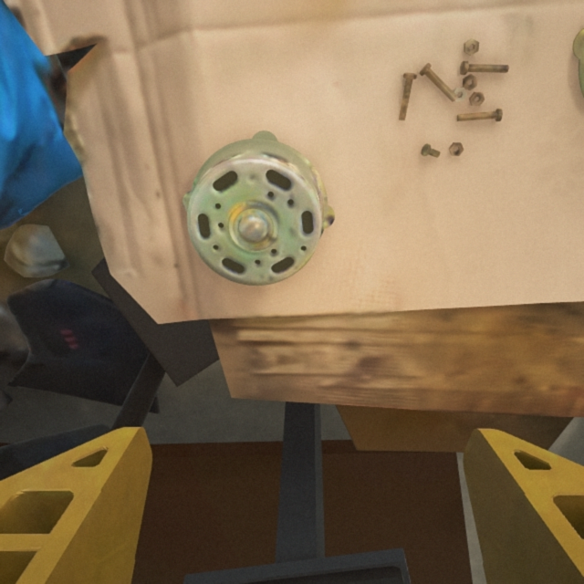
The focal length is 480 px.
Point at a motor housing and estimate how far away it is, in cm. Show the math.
Position in the image: (253, 215)
Opposite edges: (214, 271), (298, 151)
Span in pixels = sqrt((298 - 214)^2 + (271 - 151)^2) = 146 px
Actual span ≈ 8.4 cm
Depth = focal length * actual span / span in pixels = 480 * 8.4 / 146 = 27.6 cm
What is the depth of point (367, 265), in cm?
30.6
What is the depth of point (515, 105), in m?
0.259
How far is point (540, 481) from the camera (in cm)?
8.6
